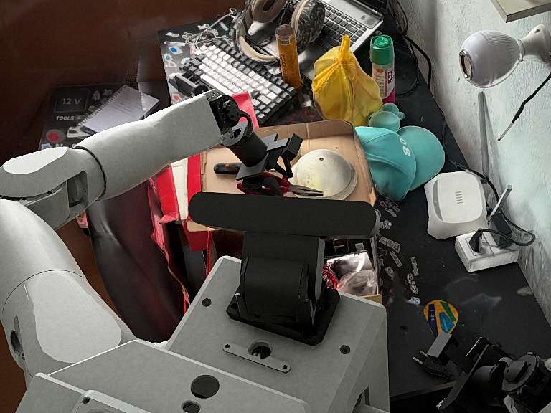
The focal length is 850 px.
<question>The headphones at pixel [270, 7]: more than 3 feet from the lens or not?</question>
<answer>yep</answer>
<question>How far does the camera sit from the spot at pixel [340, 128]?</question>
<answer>roughly 6.1 feet</answer>
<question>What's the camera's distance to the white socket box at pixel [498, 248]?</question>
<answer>roughly 5.7 feet</answer>
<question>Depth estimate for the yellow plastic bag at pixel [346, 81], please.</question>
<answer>roughly 6.2 feet</answer>
